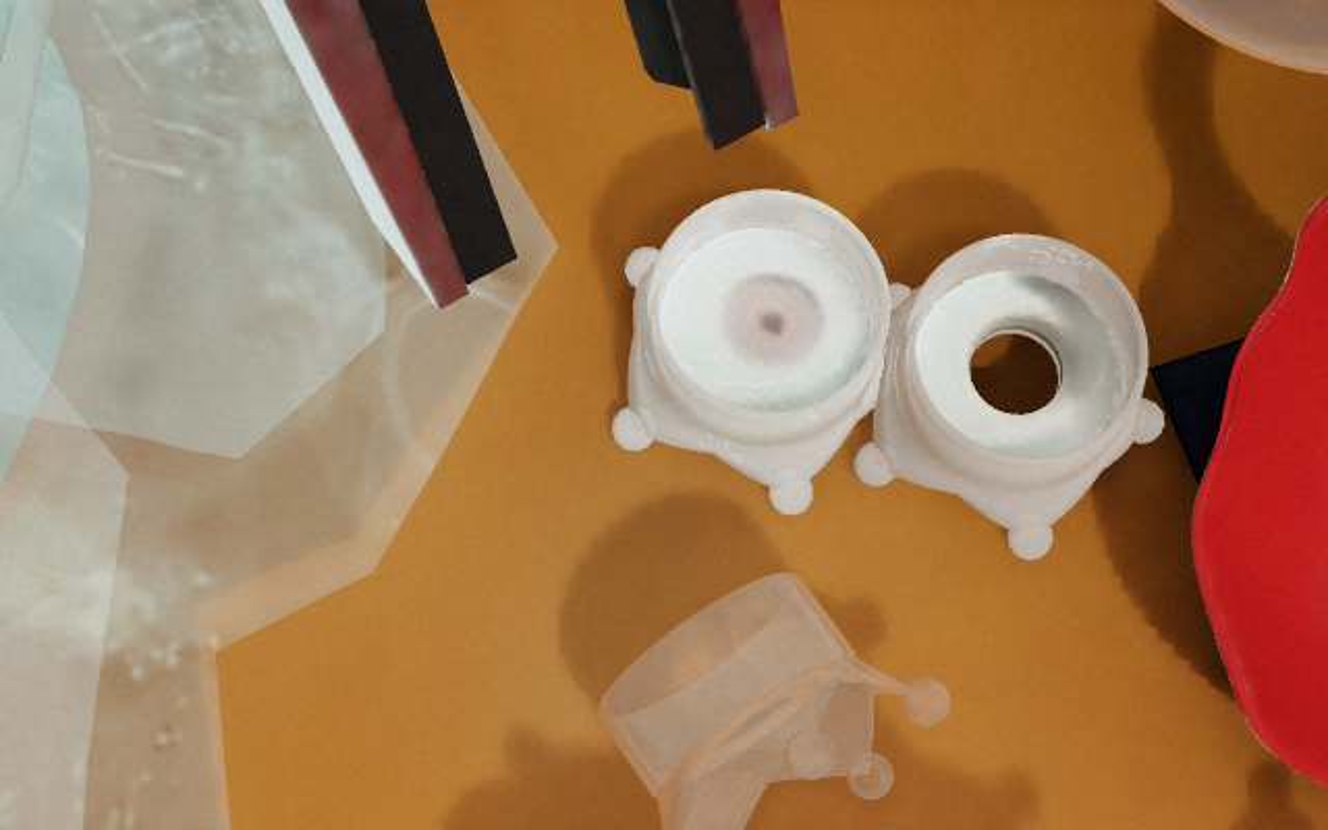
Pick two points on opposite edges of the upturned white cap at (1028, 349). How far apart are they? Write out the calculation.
Real size ≈ 4.5 cm
Edges: (958, 497), (1078, 247)
Apparent size = sqrt((1078 - 958)^2 + (497 - 247)^2) = 277 px
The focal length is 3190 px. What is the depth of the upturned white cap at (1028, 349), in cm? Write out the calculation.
Depth = focal length * real size / apparent size = 3190 * 4.5 / 277 = 51.8 cm
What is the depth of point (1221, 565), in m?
0.496
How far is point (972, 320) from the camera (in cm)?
51.6
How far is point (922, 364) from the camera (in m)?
0.514
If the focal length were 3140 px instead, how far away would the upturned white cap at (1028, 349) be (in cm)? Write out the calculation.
Depth = focal length * real size / apparent size = 3140 * 4.5 / 277 = 51.0 cm
